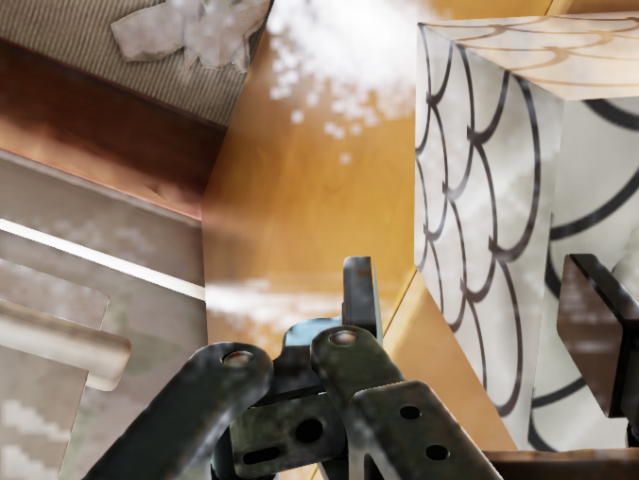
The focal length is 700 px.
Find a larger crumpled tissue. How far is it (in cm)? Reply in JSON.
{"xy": [172, 26], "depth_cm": 97.8}
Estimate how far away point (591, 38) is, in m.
0.235
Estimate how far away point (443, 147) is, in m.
0.260
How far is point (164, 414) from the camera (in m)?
0.104
